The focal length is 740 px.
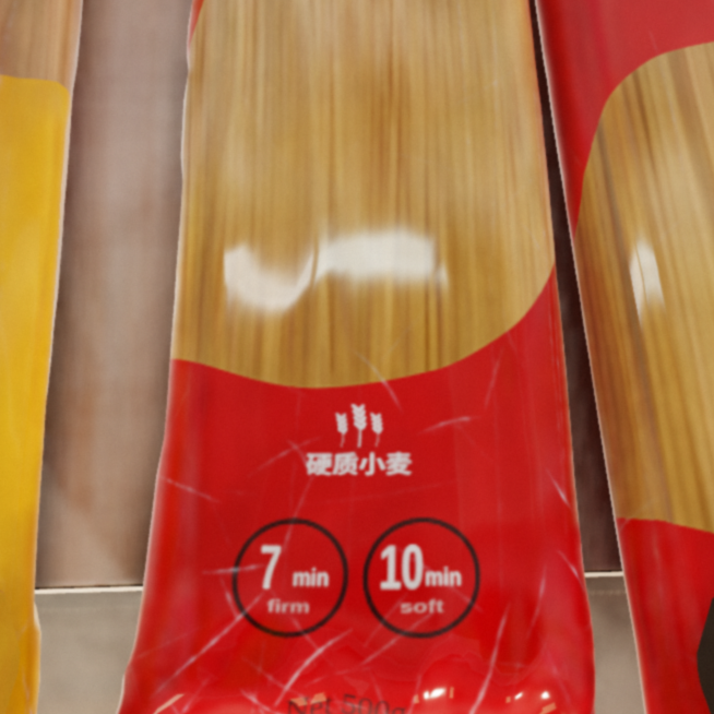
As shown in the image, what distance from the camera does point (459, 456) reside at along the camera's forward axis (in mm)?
132

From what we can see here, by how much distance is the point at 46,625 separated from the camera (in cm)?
20.4

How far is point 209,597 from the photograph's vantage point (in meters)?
0.124

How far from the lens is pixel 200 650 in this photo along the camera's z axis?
12.2cm

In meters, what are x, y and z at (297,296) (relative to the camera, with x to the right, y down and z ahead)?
(-0.011, -0.012, 0.141)

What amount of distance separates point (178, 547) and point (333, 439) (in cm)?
3.3

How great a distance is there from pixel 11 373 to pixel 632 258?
0.121 m

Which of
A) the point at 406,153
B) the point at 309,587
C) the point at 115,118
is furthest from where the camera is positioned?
the point at 115,118

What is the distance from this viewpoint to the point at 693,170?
15.5 centimetres

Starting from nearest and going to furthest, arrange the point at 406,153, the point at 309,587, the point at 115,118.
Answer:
the point at 309,587, the point at 406,153, the point at 115,118

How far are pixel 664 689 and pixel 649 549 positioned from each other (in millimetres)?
23

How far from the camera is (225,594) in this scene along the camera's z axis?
0.124 meters

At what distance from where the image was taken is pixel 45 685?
0.651 feet

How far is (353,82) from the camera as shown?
0.157 m

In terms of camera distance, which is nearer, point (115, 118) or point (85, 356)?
point (85, 356)

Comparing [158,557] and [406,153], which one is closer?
[158,557]

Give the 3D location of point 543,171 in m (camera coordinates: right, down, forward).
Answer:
(0.040, -0.040, 0.159)

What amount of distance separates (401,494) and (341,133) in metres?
0.074

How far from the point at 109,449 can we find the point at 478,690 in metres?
0.086

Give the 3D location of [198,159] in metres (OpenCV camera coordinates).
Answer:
(-0.033, -0.041, 0.154)

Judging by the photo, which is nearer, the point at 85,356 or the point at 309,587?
the point at 309,587

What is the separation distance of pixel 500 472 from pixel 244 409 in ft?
0.155

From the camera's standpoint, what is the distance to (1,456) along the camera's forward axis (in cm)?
12.9
